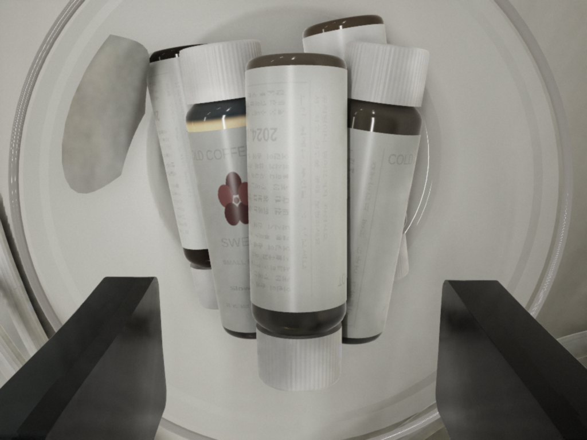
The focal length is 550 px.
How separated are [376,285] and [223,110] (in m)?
0.059

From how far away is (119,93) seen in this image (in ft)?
0.468

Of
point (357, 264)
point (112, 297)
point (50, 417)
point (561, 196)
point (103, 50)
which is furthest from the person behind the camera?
point (561, 196)

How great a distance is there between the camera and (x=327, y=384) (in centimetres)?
13.1

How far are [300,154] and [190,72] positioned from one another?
0.124 feet

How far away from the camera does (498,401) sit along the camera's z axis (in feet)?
0.189

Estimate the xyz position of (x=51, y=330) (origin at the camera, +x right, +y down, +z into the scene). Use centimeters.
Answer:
(-8.7, 4.0, 19.8)

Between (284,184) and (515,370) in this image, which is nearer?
(515,370)

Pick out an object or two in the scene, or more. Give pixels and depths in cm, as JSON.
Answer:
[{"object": "small bottle", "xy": [297, 91], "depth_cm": 11.8}]

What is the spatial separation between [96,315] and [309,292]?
0.216 ft

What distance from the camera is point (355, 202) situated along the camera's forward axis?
5.35 inches

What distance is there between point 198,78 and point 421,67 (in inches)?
2.12

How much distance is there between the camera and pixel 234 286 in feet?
0.476

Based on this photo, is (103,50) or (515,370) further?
(103,50)

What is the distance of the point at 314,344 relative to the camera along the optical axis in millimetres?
128

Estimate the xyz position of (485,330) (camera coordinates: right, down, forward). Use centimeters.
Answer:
(2.1, 1.2, 6.1)

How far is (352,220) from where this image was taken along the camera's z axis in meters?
0.137

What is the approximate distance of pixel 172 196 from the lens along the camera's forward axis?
0.541ft
